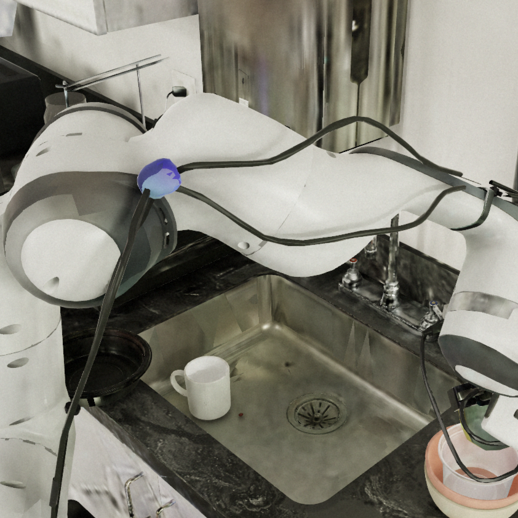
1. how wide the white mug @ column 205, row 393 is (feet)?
around 0.3 feet
